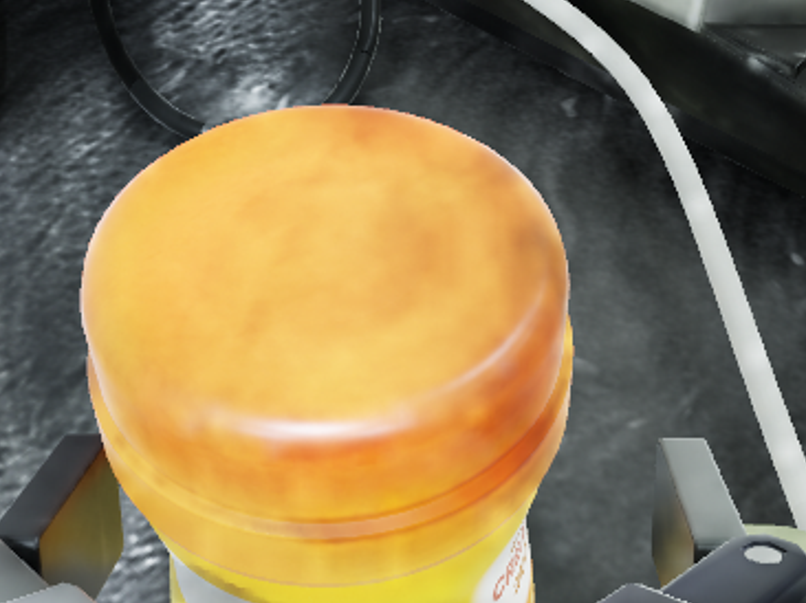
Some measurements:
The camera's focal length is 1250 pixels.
Query: how far the point at (56, 346) from gripper fingers
Measure in centimeters. Leave out the unit.
Result: 21.3
